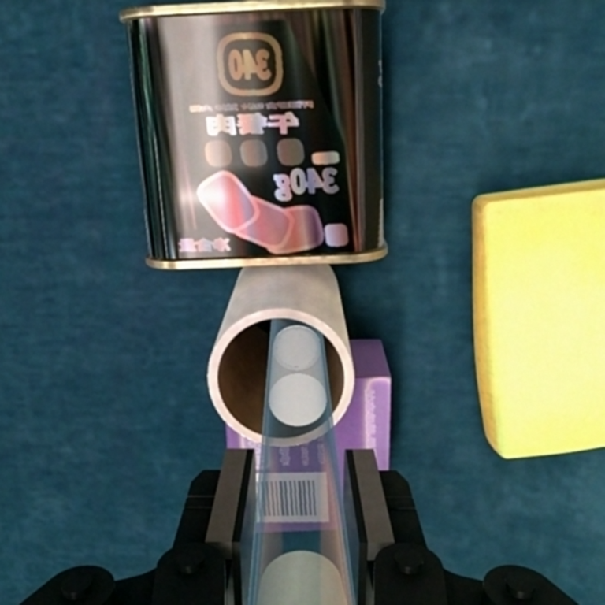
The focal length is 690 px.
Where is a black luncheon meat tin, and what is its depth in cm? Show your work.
Location: (221, 143)
Edge pixels: (137, 137), (381, 128)
Apparent size = √((381 − 137)² + (137 − 128)²) = 244 px
Physical size ≈ 8.8 cm
Depth = focal length × physical size / apparent size = 690 × 8.8 / 244 = 24.9 cm
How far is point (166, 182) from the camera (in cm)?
24.8
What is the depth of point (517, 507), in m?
0.34
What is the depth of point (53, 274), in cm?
30.8
